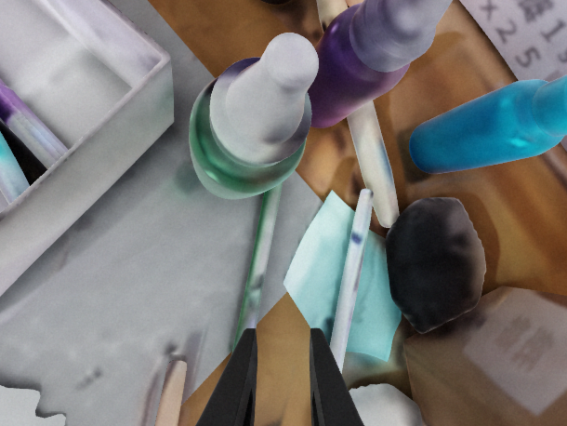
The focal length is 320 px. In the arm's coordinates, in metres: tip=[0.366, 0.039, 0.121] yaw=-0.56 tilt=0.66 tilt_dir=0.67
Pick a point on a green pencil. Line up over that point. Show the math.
Green pencil: at (256, 289)
Where the gripper would land: (258, 298)
Offset right in the image ≈ -0.001 m
Offset up in the image ≈ 0.004 m
Image right, in the arm's axes = (cos(yaw), sin(yaw)) = (cos(-0.56), sin(-0.56)) = (0.847, -0.531)
Image up, in the arm's axes = (-sin(yaw), cos(yaw)) = (0.531, 0.847)
Move = offset right * image right + offset up * image up = -0.001 * (0.847, -0.531) + 0.004 * (0.531, 0.847) = (0.001, 0.004) m
New position = tip + move = (0.366, 0.039) + (0.001, 0.004) = (0.367, 0.043) m
Length of the move = sqrt(0.001^2 + 0.004^2) = 0.004 m
Lined up before moving (within 0.02 m)? 0.004 < 0.02, so yes
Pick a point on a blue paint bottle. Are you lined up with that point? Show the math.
Blue paint bottle: at (432, 145)
Where the gripper would land: (258, 298)
Offset right in the image ≈ 0.086 m
Offset up in the image ≈ 0.073 m
Image right, in the arm's axes = (cos(yaw), sin(yaw)) = (cos(-0.56), sin(-0.56)) = (0.847, -0.531)
Image up, in the arm's axes = (-sin(yaw), cos(yaw)) = (0.531, 0.847)
Move = offset right * image right + offset up * image up = 0.086 * (0.847, -0.531) + 0.073 * (0.531, 0.847) = (0.112, 0.016) m
New position = tip + move = (0.366, 0.039) + (0.112, 0.016) = (0.478, 0.055) m
Length of the move = sqrt(0.112^2 + 0.016^2) = 0.113 m
Lined up (within 0.02 m)? 0.113 >= 0.02, so no
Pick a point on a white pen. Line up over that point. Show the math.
White pen: at (344, 300)
Where the gripper would land: (258, 298)
Offset right in the image ≈ 0.043 m
Offset up in the image ≈ -0.004 m
Image right, in the arm's axes = (cos(yaw), sin(yaw)) = (cos(-0.56), sin(-0.56)) = (0.847, -0.531)
Image up, in the arm's axes = (-sin(yaw), cos(yaw)) = (0.531, 0.847)
Move = offset right * image right + offset up * image up = 0.043 * (0.847, -0.531) + (-0.004) * (0.531, 0.847) = (0.034, -0.026) m
New position = tip + move = (0.366, 0.039) + (0.034, -0.026) = (0.400, 0.013) m
Length of the move = sqrt(0.034^2 + (-0.026)^2) = 0.043 m
Lined up before moving (within 0.02 m)? 0.043 >= 0.02, so no
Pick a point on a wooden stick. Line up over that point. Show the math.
Wooden stick: at (174, 389)
Where the gripper would land: (258, 298)
Offset right in the image ≈ -0.036 m
Offset up in the image ≈ -0.038 m
Image right, in the arm's axes = (cos(yaw), sin(yaw)) = (cos(-0.56), sin(-0.56)) = (0.847, -0.531)
Image up, in the arm's axes = (-sin(yaw), cos(yaw)) = (0.531, 0.847)
Move = offset right * image right + offset up * image up = -0.036 * (0.847, -0.531) + (-0.038) * (0.531, 0.847) = (-0.051, -0.013) m
New position = tip + move = (0.366, 0.039) + (-0.051, -0.013) = (0.315, 0.026) m
Length of the move = sqrt((-0.051)^2 + (-0.013)^2) = 0.053 m
Lined up before moving (within 0.02 m)? 0.053 >= 0.02, so no
